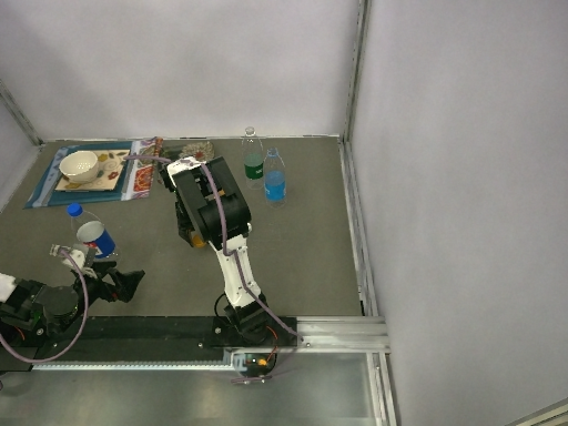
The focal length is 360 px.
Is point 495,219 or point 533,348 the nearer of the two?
point 533,348

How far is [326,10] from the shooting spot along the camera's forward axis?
105.6 cm

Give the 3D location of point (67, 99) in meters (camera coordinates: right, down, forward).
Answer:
(-0.774, -0.406, 1.293)

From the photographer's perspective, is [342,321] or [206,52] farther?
[206,52]

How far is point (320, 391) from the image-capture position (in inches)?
31.32

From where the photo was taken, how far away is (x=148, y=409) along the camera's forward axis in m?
0.782

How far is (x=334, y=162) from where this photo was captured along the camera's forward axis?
1265 mm

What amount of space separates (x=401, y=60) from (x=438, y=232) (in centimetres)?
38.9

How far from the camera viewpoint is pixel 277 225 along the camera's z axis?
1.094 metres

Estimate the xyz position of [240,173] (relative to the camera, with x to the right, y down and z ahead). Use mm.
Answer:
(-150, -135, 1244)

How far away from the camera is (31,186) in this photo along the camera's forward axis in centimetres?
123.3

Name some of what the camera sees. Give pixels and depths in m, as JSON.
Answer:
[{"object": "white dish", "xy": [79, 160], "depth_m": 1.247}, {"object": "blue patterned cloth", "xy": [139, 178], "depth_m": 1.241}, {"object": "clear bottle", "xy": [277, 172], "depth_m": 1.013}]

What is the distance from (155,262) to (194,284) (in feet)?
0.465

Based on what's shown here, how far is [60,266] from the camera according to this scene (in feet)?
3.358

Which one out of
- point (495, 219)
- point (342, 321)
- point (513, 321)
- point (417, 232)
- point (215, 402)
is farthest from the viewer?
point (342, 321)

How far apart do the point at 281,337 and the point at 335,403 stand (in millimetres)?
181

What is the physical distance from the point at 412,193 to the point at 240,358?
537mm

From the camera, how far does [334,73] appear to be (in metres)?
1.207
